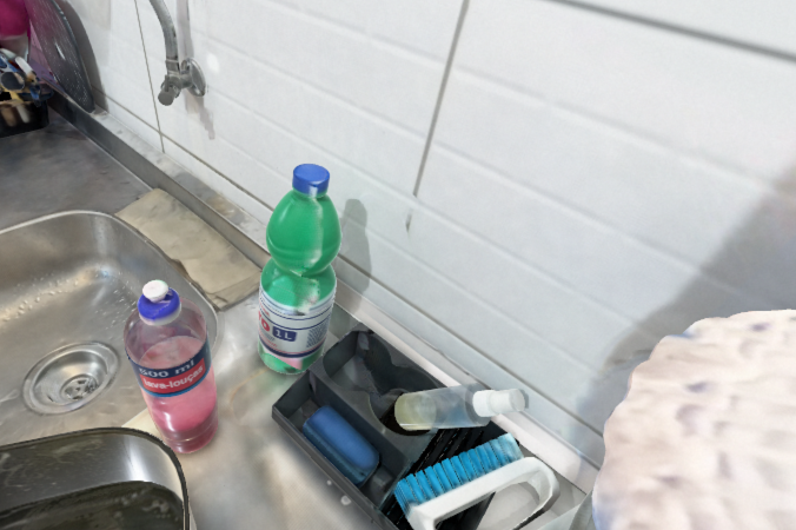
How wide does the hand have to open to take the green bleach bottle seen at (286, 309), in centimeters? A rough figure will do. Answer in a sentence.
That'd be about 9 cm.
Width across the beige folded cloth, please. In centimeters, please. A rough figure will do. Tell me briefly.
Around 8 cm, I'd say.
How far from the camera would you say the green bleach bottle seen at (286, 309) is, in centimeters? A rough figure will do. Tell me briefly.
44 cm from the camera.
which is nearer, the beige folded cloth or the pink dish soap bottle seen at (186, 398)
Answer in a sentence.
It looks like the pink dish soap bottle is nearer.
